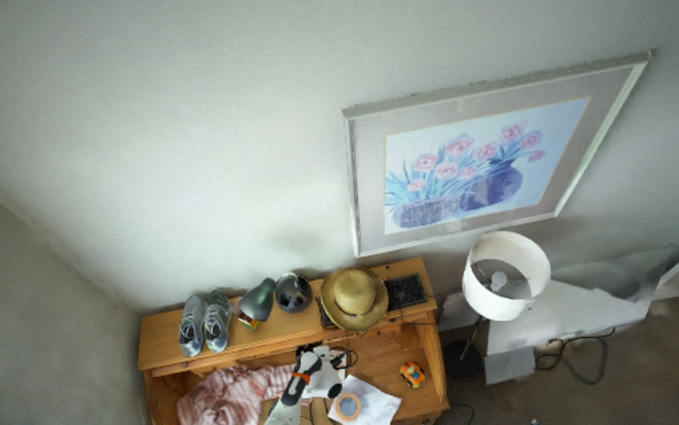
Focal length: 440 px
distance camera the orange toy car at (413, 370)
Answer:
2.06 m
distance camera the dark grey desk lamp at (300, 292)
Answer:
1.84 m
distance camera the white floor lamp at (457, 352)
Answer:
2.83 m
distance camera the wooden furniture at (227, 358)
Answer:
1.85 m
